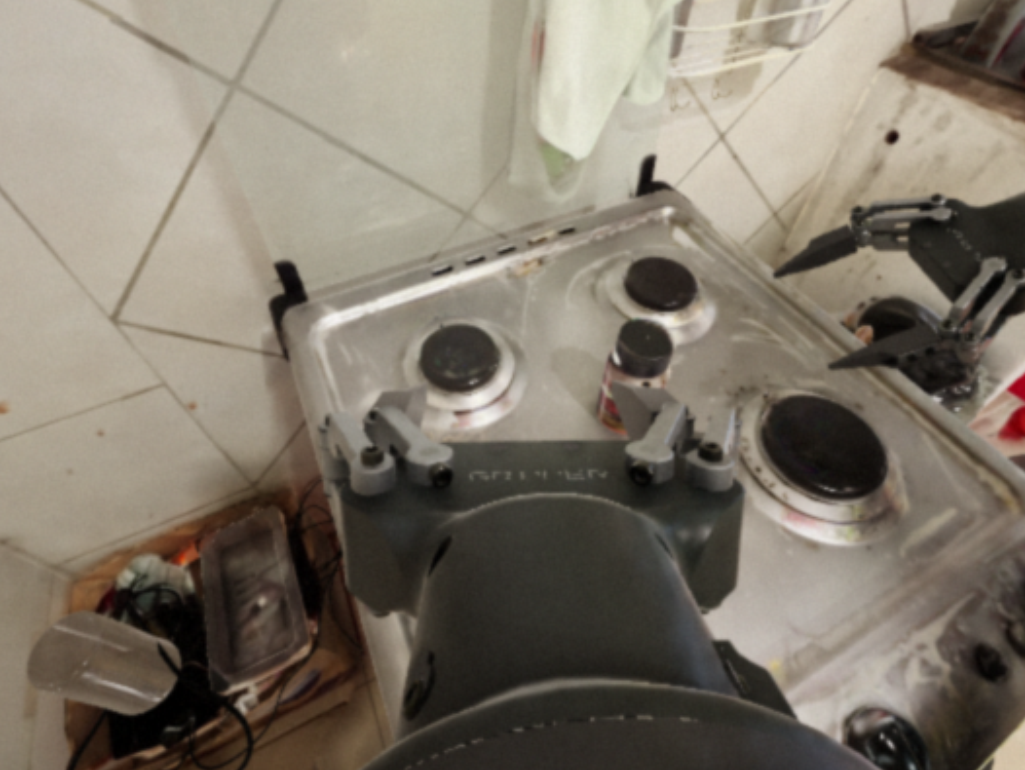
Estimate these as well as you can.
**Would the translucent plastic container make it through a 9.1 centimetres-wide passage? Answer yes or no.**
no

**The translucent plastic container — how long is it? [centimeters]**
26.7 centimetres

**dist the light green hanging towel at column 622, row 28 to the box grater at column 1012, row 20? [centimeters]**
80.5 centimetres

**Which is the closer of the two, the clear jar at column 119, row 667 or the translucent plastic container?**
the clear jar

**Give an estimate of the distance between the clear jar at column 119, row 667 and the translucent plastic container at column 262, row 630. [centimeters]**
20.5 centimetres

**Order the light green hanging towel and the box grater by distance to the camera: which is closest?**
the light green hanging towel

